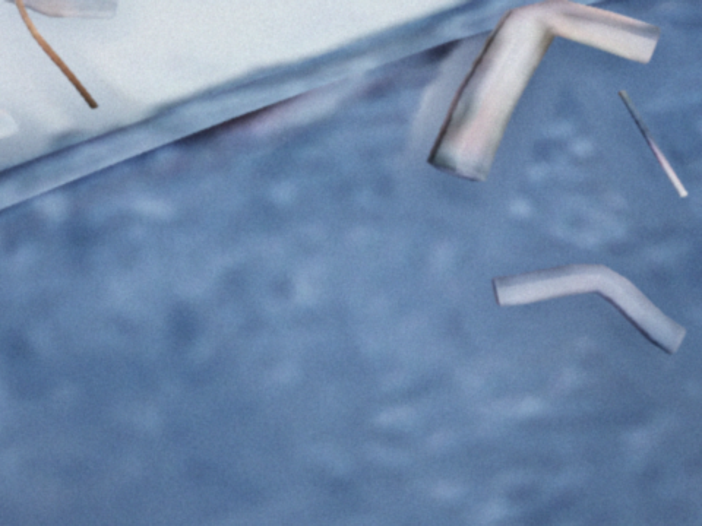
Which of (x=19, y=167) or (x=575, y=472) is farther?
(x=19, y=167)

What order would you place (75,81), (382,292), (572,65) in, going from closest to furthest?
(382,292)
(572,65)
(75,81)

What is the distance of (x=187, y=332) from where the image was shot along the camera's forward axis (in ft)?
0.937

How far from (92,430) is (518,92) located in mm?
99

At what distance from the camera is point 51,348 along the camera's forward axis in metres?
0.281

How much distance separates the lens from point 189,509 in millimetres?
270

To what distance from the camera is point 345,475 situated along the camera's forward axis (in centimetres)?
27.6

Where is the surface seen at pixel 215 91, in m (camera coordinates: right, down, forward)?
(-0.028, -0.035, 0.351)

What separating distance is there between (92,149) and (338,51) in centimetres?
5.8

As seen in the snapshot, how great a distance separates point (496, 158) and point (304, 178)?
35 millimetres

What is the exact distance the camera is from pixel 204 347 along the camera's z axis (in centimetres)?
28.5

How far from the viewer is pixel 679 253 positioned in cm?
29.8

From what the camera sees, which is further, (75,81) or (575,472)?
(75,81)

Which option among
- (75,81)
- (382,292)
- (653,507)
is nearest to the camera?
(653,507)

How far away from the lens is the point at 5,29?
36.0cm

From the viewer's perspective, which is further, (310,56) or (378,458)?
(310,56)

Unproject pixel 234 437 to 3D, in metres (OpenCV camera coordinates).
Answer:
(-0.019, 0.028, 0.278)

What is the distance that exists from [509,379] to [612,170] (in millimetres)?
47

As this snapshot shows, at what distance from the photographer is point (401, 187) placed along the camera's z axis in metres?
0.301

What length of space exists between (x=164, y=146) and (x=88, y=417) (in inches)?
2.09

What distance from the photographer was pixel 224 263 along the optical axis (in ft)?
0.953

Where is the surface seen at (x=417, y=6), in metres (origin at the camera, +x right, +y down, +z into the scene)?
(0.014, -0.056, 0.373)

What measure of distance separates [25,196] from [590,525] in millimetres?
125
